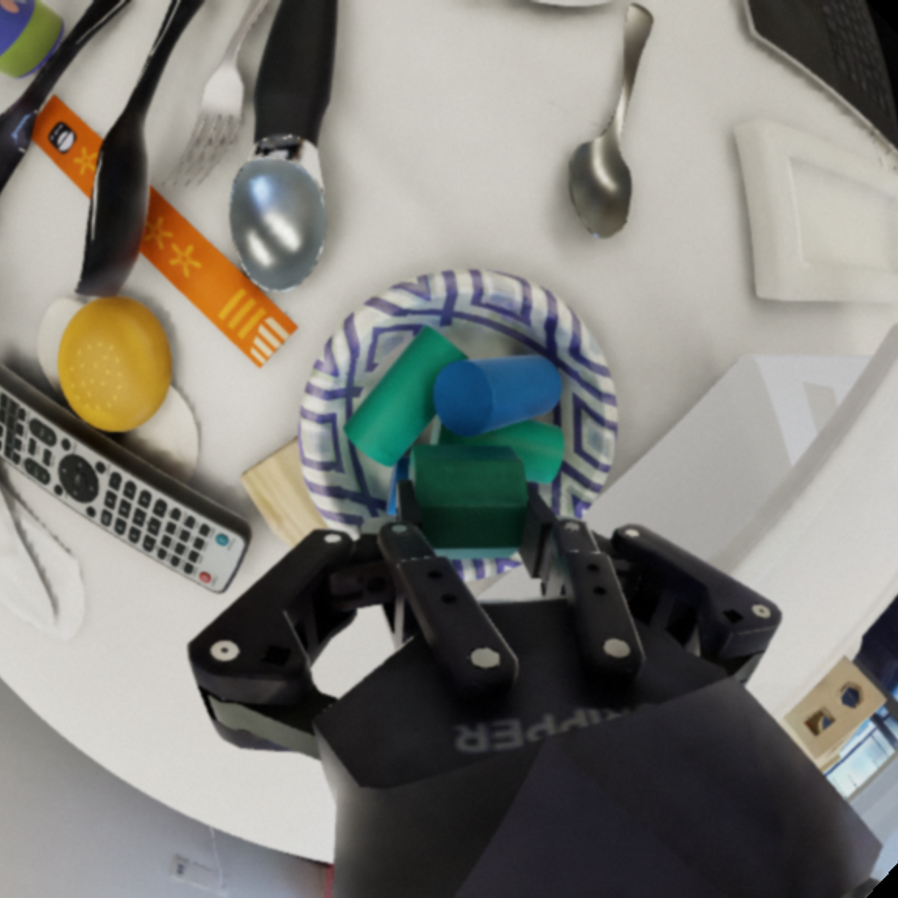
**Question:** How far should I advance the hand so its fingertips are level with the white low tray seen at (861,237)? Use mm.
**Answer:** 62 millimeters.

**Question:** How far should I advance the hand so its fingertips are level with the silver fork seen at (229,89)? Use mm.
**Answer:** 50 millimeters.

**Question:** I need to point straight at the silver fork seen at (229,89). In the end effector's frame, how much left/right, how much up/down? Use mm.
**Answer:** Left by 105 millimeters, up by 189 millimeters.

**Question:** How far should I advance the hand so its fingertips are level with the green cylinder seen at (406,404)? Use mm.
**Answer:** 25 millimeters.

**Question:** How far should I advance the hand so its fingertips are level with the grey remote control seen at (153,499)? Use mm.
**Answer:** 36 millimeters.

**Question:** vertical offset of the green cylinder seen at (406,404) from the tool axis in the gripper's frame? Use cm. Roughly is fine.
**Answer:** Up by 3 centimeters.

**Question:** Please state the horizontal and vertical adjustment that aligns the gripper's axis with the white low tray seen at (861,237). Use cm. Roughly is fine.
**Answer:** Right by 34 centimeters, up by 17 centimeters.

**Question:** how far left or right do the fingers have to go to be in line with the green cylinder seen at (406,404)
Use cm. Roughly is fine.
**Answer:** Left by 2 centimeters.

